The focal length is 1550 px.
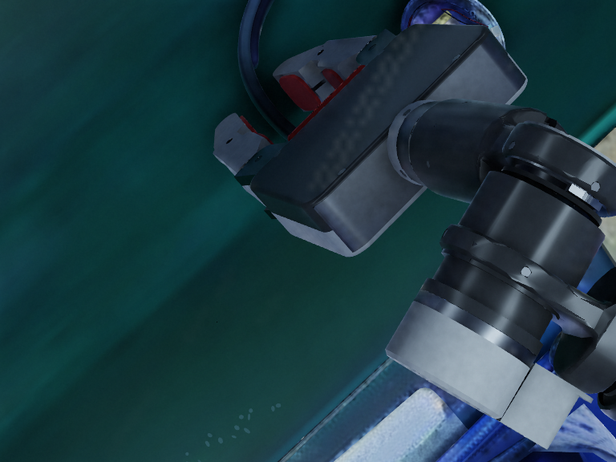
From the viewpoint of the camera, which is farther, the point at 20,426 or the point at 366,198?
the point at 20,426

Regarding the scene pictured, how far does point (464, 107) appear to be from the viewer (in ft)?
2.510

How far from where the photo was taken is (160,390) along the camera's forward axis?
1.058 metres

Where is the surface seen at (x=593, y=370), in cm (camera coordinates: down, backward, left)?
(6.0, -67.3, -12.4)

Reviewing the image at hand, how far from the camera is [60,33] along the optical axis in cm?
108.5

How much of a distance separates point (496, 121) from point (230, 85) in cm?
40.4

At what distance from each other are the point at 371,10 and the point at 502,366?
0.504 metres

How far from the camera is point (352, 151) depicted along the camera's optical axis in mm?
839

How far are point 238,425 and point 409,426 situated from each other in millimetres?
118

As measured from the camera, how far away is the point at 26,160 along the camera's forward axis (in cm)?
106.9

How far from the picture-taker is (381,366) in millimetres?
1077

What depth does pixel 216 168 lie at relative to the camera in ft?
3.562

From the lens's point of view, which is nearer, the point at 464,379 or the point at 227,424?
the point at 464,379

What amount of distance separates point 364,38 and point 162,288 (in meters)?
0.226

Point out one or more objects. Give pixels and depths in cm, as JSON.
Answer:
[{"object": "dark blue headphones", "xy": [253, 19], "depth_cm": 107.4}]

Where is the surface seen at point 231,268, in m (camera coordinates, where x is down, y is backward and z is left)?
(0.026, -1.077, 0.053)

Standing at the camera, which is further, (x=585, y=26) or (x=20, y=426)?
(x=585, y=26)

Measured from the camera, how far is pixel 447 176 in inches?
29.80
